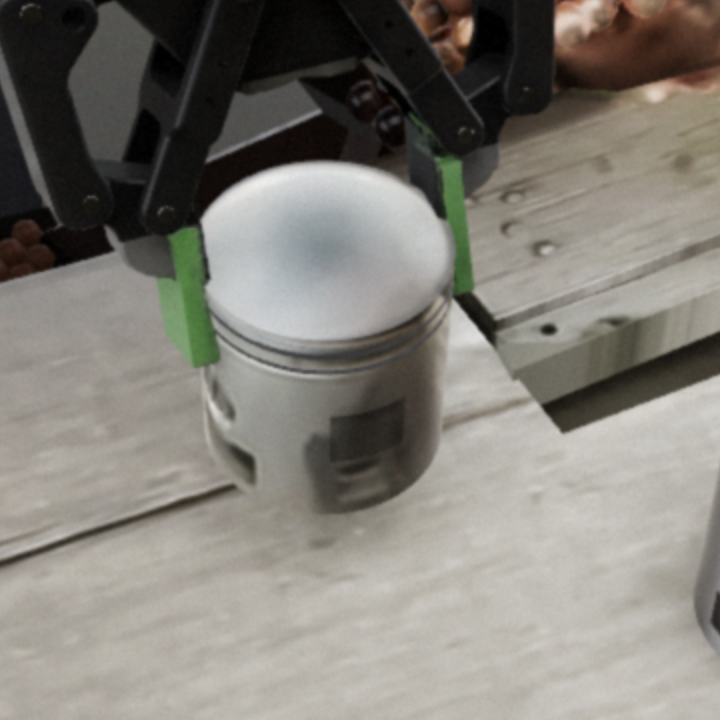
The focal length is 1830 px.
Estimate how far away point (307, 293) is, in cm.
45.1
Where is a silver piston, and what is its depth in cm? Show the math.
Location: (299, 411)
Opposite edges: (327, 160), (331, 513)
Span in the image = √((331 - 327)² + (513 - 160)²) = 353 px
True span ≈ 9.5 cm
Distance from the camera = focal length · true span / span in the image = 1830 · 9.5 / 353 = 49.2 cm
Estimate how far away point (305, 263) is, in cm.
45.6
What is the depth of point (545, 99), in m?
0.470
